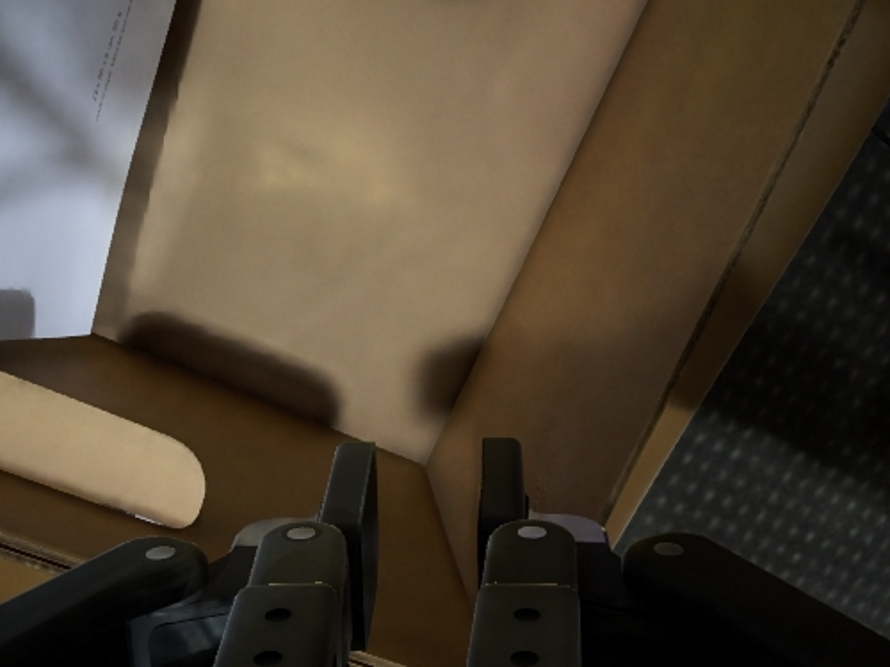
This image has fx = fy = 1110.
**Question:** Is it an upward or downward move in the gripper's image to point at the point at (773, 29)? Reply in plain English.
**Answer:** Go up.

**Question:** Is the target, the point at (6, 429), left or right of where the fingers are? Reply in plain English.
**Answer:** Going by the photo, left.

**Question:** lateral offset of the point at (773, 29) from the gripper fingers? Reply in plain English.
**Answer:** It's 10.1 centimetres right.

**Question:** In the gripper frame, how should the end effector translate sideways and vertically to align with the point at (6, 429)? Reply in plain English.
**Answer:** The gripper should go 13.6 centimetres left and 3.7 centimetres down.

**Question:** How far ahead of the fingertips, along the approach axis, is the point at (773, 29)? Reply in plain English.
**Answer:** Approx. 18.2 centimetres.

